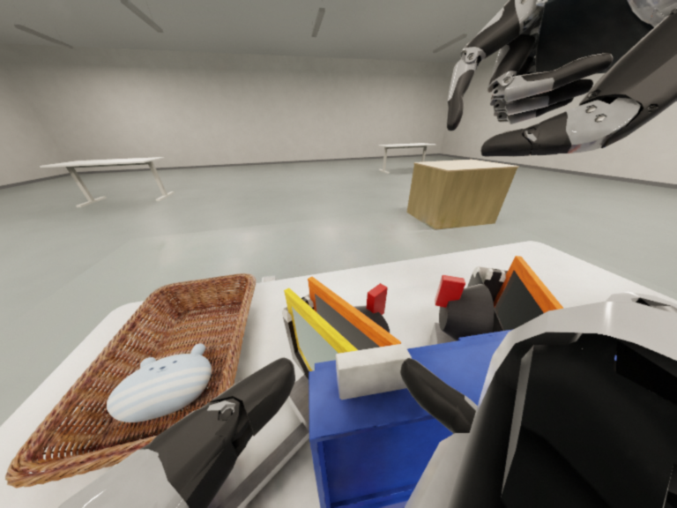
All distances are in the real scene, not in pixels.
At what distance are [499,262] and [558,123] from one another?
0.579 m

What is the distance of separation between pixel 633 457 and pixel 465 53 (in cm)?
22.0

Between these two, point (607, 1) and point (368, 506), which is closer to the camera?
point (607, 1)

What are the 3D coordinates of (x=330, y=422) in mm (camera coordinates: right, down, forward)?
(-4, 75, 90)

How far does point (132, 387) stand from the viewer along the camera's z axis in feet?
0.804

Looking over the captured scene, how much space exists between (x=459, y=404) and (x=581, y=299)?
63.2 centimetres

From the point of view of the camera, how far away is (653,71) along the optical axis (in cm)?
9.4

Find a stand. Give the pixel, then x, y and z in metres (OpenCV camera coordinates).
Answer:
(300,400), at (-0.048, 0.184, 0.254)

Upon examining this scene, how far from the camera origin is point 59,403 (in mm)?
239

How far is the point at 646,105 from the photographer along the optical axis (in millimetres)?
95

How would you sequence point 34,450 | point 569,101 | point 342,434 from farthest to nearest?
1. point 34,450
2. point 569,101
3. point 342,434

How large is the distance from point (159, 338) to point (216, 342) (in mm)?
103

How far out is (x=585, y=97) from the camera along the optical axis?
4.26 inches

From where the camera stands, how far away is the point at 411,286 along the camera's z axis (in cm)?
49.6

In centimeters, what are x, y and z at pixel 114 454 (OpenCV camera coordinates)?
(-22.2, 19.9, 20.1)

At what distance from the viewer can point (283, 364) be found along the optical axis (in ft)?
0.236

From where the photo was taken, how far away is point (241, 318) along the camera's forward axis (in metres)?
0.345

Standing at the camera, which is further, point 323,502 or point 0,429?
point 0,429

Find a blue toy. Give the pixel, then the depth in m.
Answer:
(147,401), 0.238 m
